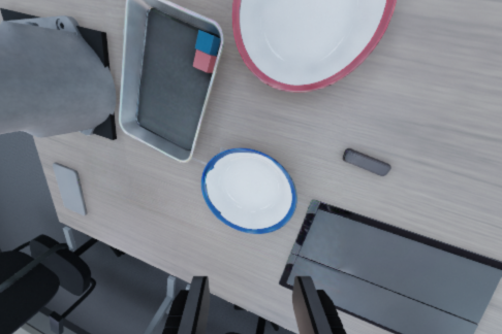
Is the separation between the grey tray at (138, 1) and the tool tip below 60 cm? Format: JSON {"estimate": true}
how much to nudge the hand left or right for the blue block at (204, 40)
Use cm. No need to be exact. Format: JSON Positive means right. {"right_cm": -5}
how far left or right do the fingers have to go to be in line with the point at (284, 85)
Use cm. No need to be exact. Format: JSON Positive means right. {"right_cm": 4}
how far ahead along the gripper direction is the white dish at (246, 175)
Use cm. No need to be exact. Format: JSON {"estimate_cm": 21}
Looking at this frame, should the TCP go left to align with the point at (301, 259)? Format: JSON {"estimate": false}
